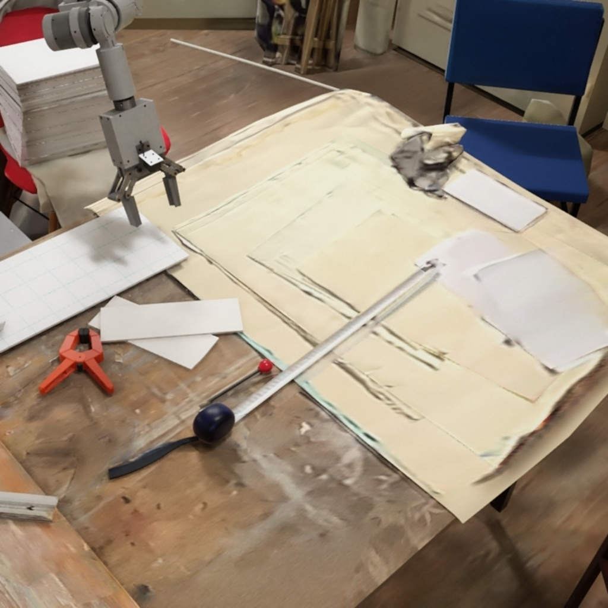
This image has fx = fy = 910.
checking depth order, the dark blue tape measure at pixel (219, 423) or the white rectangular slab at pixel (516, 212) nearer the camera?
the dark blue tape measure

Say the depth of the crumpled grey cloth at pixel (423, 162). (in meters)
1.97 m

What's the z-distance of the white paper sheet at pixel (525, 282) from the camera in meters?
1.73 m

Is it the point at (504, 130) or the white strip at pixel (202, 317) that's closer to the camera?
the white strip at pixel (202, 317)

Could you check which is nearer to the camera, the point at (43, 290) or the point at (390, 190)?
the point at (43, 290)

